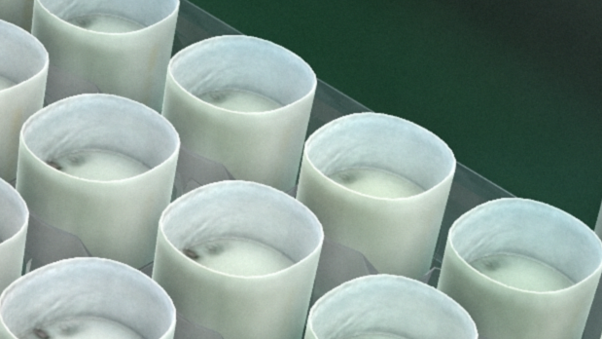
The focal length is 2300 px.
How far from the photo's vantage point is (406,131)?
0.455m

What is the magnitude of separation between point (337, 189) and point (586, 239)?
0.157ft

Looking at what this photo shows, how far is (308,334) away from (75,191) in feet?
0.183

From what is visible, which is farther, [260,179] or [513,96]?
[513,96]

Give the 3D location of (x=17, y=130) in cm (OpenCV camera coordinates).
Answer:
(-5.5, -0.8, 44.8)

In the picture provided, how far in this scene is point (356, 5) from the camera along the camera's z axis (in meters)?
0.575

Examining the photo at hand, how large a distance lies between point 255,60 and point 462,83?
0.304 ft

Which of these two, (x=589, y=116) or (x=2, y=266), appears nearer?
(x=2, y=266)

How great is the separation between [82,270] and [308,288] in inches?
1.70

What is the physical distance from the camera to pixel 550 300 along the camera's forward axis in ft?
1.359

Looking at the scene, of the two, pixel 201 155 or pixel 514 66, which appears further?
pixel 514 66

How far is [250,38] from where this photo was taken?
471 millimetres

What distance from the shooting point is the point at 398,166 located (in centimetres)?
45.9

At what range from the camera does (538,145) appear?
1.753 ft

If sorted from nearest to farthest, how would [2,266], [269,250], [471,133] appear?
1. [2,266]
2. [269,250]
3. [471,133]

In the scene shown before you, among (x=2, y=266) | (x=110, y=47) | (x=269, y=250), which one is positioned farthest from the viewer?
(x=110, y=47)

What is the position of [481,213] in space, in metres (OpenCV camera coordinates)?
(0.034, 0.008, 0.434)

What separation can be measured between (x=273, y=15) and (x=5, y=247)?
0.179 m

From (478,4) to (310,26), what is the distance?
1.95 inches

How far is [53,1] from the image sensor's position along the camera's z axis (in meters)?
0.483

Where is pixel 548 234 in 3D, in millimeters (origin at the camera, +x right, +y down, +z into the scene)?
(47, 12, 439)

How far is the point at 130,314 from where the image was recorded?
403 millimetres

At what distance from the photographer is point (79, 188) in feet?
1.377
